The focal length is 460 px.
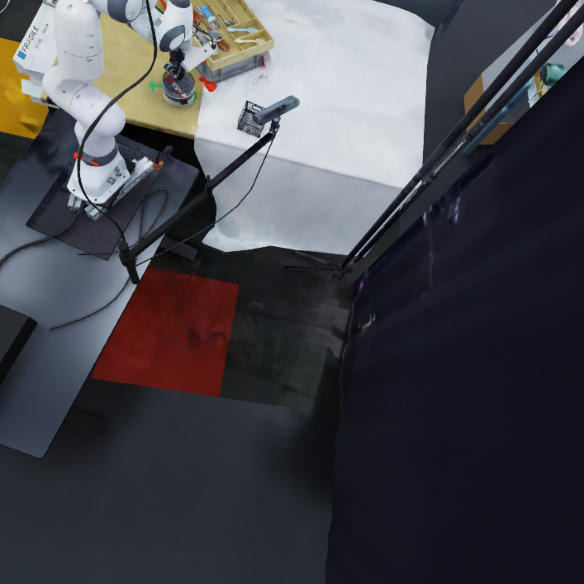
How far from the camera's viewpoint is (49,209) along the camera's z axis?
64.17 inches

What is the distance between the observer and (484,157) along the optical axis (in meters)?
1.395

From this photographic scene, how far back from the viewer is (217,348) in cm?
234.3

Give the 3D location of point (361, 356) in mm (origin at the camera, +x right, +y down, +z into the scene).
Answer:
(330, 306, 2163)

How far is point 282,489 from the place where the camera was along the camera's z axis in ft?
7.217

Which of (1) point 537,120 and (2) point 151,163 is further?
(2) point 151,163

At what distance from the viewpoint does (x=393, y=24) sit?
2.204 metres

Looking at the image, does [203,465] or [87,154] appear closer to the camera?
[87,154]

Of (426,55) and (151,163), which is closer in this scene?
(151,163)

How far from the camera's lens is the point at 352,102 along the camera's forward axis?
207.7 centimetres

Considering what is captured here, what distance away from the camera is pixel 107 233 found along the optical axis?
1.644m

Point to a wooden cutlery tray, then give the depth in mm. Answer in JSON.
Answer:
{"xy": [214, 3], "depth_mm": 1936}

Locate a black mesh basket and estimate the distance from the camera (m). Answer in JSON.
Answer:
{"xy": [245, 129], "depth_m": 1.914}

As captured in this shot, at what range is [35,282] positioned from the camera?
1.558 meters

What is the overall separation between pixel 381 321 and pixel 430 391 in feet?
2.002

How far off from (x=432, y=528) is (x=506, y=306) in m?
0.689

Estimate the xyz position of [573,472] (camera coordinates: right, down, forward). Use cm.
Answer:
(53.2, 34.0, 85.4)

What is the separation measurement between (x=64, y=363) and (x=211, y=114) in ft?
3.691

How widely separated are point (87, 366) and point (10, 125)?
1731 millimetres
